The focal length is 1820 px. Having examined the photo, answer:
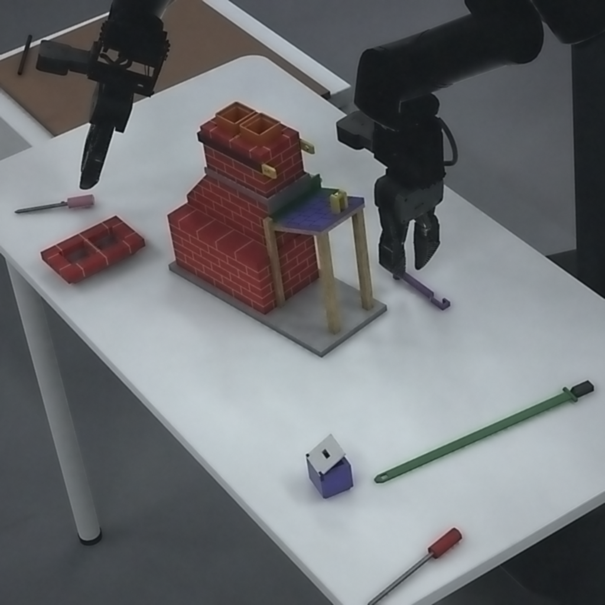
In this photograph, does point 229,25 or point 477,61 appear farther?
point 229,25

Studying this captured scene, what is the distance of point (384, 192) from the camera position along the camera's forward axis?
2440 millimetres

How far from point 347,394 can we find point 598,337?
350 millimetres

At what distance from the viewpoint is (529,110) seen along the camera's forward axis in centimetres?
430.3

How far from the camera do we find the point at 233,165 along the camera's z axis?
97.39 inches

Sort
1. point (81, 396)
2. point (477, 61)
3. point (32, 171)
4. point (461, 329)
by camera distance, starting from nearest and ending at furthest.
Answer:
point (477, 61)
point (461, 329)
point (32, 171)
point (81, 396)

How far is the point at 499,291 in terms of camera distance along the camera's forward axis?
254.5 centimetres

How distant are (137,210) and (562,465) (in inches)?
33.87

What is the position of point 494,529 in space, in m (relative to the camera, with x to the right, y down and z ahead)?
(0.231, 0.274, 2.189)

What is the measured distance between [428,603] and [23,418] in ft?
5.542

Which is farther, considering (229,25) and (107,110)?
(229,25)

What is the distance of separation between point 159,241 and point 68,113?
3.312 feet

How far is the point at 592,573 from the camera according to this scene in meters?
2.927

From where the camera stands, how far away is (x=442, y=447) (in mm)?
2305

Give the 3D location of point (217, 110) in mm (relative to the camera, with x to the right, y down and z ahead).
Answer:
(-140, -316, 2999)

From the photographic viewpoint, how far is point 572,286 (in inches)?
99.83

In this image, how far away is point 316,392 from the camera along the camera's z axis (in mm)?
2422
